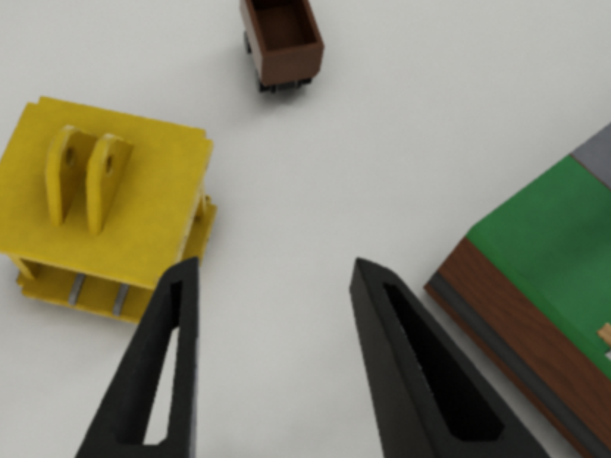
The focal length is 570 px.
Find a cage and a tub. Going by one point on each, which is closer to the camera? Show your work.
Cage: pixel (62, 159), depth ≈ 17.2 cm
Tub: pixel (287, 62), depth ≈ 23.4 cm
Comparison: 17.2 < 23.4
Closer to the camera: cage
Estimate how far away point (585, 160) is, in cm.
18.5
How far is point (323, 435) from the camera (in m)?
0.207
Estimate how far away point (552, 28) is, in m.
0.272
